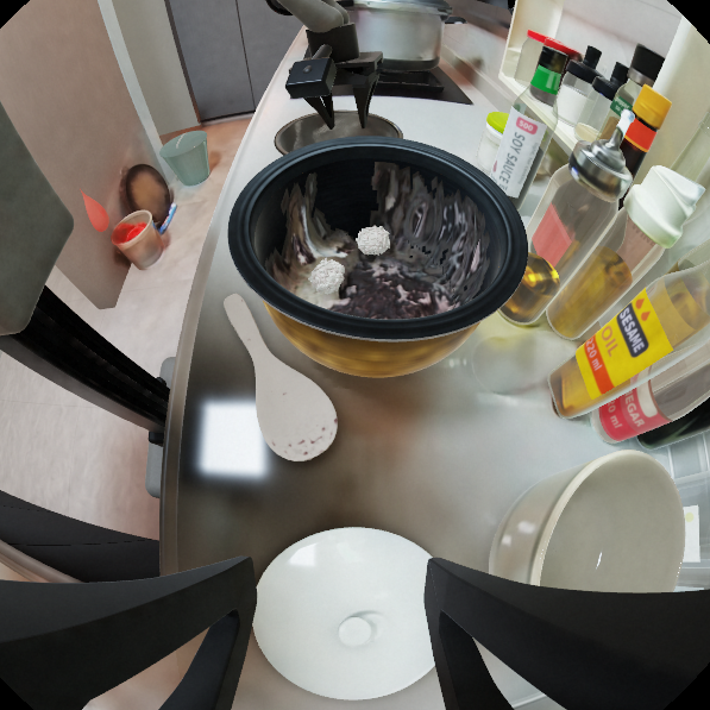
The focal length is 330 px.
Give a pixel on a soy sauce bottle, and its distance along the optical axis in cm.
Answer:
(513,155), 34.0 cm

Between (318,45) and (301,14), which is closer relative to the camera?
(301,14)

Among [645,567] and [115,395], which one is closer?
[645,567]

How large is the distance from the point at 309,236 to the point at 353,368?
0.18 m

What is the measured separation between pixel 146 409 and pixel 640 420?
0.82 meters

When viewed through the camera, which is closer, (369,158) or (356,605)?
(356,605)

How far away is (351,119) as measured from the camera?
415 millimetres

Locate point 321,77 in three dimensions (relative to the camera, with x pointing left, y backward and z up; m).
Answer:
(0.029, -0.224, 0.254)

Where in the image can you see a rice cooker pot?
(266,246)

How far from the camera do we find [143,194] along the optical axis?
1.36 metres

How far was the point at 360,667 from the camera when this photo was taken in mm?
182

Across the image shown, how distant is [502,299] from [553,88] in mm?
315

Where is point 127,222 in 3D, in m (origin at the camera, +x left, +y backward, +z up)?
(1.141, -1.279, 0.665)

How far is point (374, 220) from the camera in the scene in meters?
0.36

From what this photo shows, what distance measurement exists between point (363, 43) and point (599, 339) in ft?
2.74

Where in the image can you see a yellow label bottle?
[671,321]

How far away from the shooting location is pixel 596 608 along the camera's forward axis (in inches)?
0.83

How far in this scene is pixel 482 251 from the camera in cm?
29.1

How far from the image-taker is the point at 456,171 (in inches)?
10.47

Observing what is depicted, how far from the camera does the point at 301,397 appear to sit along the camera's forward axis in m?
0.30
